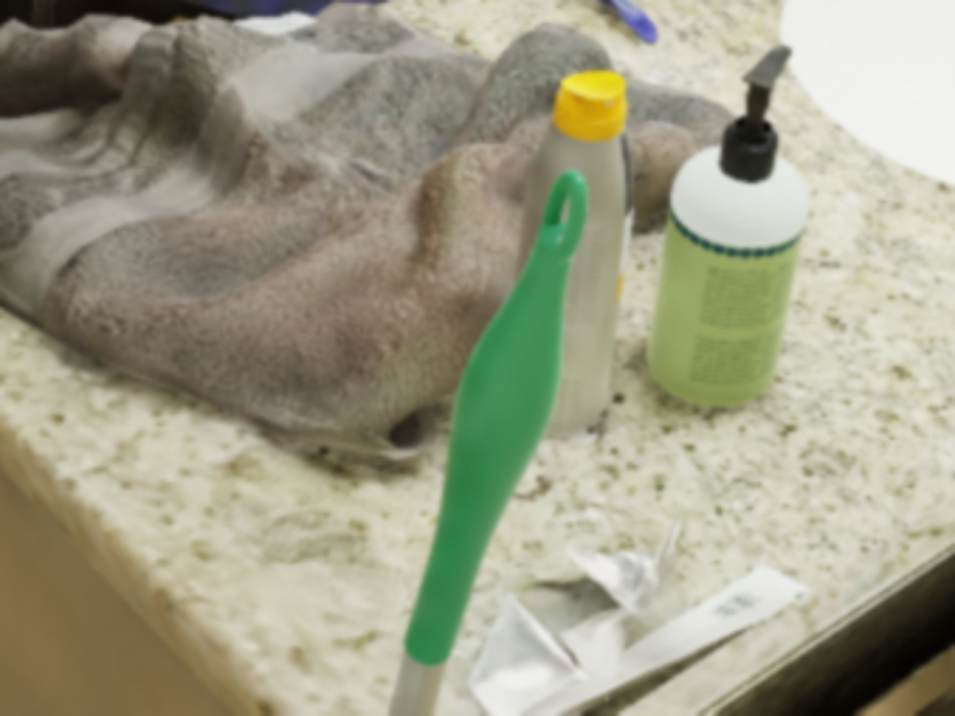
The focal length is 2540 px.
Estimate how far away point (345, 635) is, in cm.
112.3
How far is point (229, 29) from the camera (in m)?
1.380
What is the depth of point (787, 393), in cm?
128.9
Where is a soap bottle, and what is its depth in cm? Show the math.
Location: (722, 356)
Edge pixels: (659, 267), (791, 289)
Span in pixels = sqrt((791 - 659)^2 + (289 - 267)^2) = 134 px
Actual span: about 6.6 cm
Depth = focal length * actual span / span in pixels = 2540 * 6.6 / 134 = 125.1 cm
